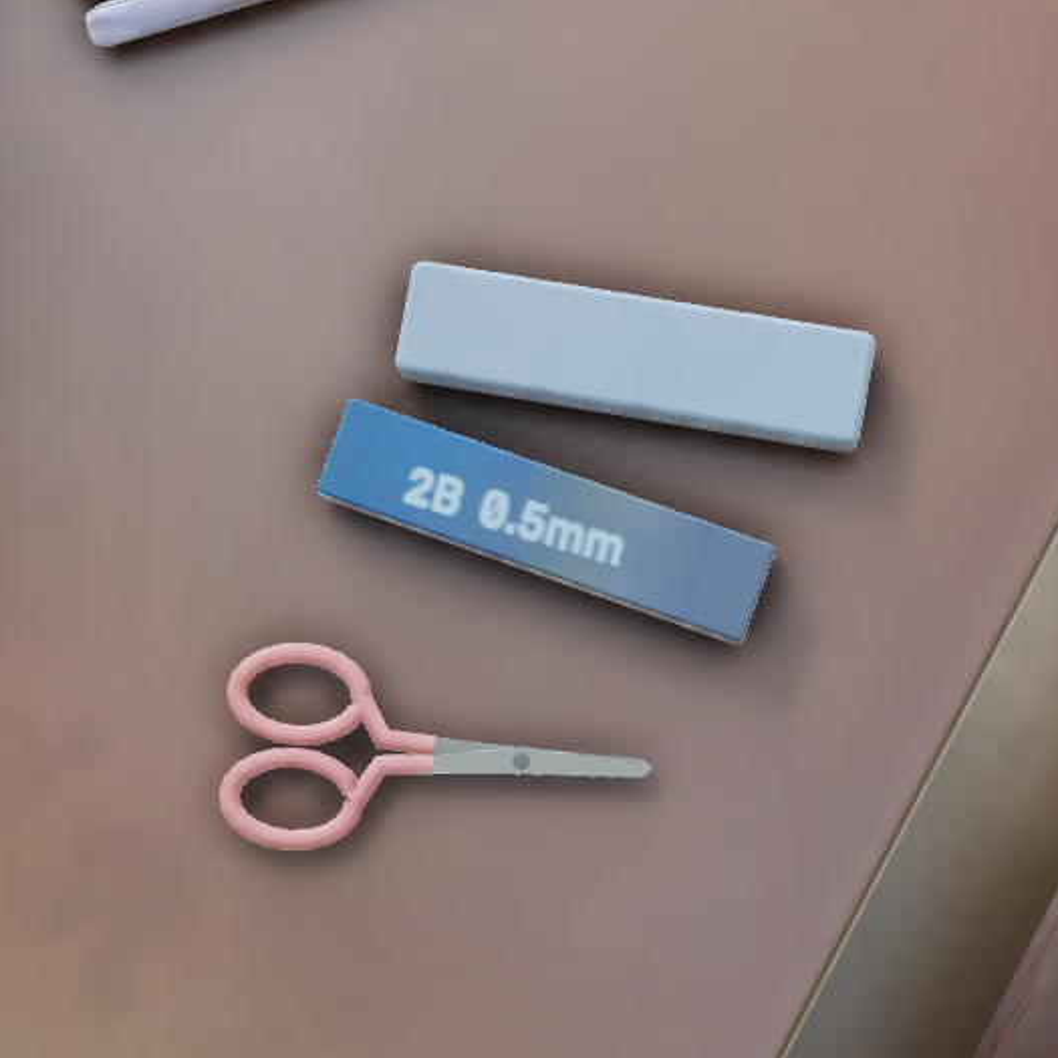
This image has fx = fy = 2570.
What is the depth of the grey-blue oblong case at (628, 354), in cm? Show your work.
Physical size ~ 10.6 cm
Edge pixels: (403, 317), (866, 394)
Size in the image = sqrt((866 - 403)**2 + (394 - 317)**2) = 469 px
Distance = focal length * physical size / size in the image = 2570 * 10.6 / 469 = 58.1 cm
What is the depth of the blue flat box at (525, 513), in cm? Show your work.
Physical size ~ 10.2 cm
Edge pixels: (332, 445), (757, 596)
Size in the image = sqrt((757 - 332)**2 + (596 - 445)**2) = 451 px
Distance = focal length * physical size / size in the image = 2570 * 10.2 / 451 = 58.1 cm
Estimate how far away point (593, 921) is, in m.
0.583
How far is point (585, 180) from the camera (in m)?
0.598
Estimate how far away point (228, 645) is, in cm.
59.6
